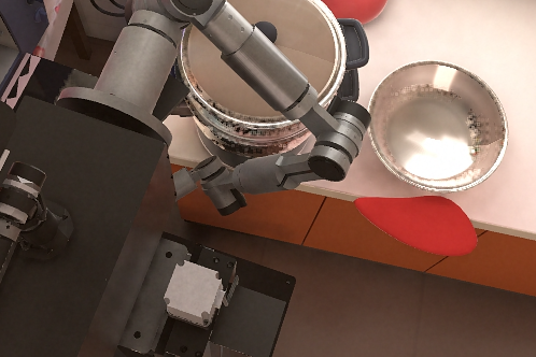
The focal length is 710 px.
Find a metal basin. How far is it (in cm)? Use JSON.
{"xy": [447, 103], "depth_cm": 154.5}
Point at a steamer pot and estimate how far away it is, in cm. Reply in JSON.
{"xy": [233, 144], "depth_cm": 130.4}
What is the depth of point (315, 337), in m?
2.095
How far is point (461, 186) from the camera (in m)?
1.403
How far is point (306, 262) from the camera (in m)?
2.171
